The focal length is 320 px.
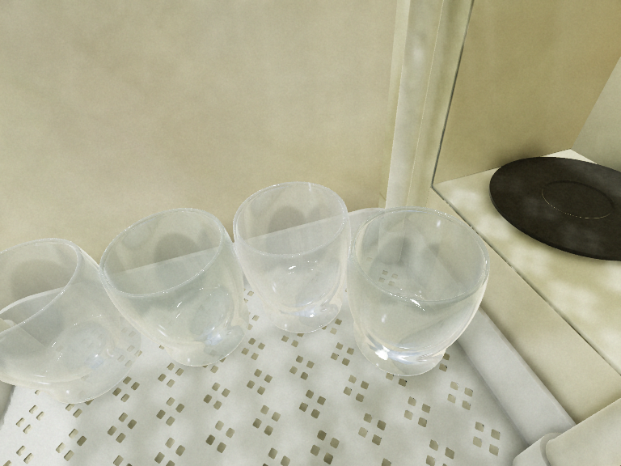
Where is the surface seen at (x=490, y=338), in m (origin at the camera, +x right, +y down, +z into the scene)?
(0.102, 0.060, 0.184)

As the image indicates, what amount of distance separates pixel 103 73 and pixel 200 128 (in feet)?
0.186

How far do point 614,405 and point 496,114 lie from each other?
15.0 cm

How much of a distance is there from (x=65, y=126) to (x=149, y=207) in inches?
2.72

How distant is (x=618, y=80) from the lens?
192 mm

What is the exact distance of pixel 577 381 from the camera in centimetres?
14.1

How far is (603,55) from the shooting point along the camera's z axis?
0.184 meters

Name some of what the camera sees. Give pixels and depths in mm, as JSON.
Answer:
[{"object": "tumbler", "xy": [143, 270], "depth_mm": 211}, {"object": "black coaster", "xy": [569, 222], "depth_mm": 173}]

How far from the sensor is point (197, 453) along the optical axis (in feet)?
0.588

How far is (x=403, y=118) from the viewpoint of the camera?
183 millimetres

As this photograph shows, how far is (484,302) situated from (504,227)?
45 mm

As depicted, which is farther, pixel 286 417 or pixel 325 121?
pixel 325 121

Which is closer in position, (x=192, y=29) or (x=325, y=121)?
(x=192, y=29)

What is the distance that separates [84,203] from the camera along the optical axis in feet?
0.721

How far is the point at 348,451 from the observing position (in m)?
0.175

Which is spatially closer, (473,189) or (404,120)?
(404,120)

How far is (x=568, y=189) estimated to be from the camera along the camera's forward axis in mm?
194

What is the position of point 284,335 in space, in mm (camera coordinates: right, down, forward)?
(-18, 71, 227)
